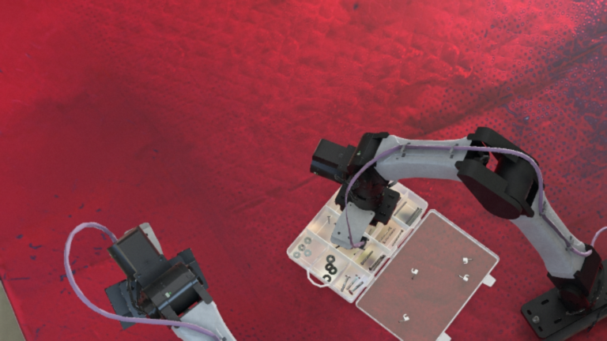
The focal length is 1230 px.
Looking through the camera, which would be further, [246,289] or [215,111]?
[215,111]

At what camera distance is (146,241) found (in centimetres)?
170.4

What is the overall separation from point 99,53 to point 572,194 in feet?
3.17

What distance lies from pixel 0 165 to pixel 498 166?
972 millimetres

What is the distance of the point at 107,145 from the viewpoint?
2.37 m

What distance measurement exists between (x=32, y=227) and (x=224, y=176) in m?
0.37

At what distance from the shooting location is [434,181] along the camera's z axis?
2330 mm

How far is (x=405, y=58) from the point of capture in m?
2.45

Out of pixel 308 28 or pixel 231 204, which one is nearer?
pixel 231 204

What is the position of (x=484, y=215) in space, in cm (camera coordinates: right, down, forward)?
(33.7, 8.3, 229.8)

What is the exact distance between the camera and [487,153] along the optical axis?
6.329 feet

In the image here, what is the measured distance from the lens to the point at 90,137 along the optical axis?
237.8 cm

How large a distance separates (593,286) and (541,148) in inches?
13.73

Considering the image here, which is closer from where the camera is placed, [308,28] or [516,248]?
[516,248]

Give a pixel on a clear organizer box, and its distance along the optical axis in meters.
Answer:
(416, 297), 2.220 meters

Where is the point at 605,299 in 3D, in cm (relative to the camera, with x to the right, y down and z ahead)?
(52.8, 22.6, 215.8)

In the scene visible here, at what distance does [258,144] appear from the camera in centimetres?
236.8

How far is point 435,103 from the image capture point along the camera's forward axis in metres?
2.40
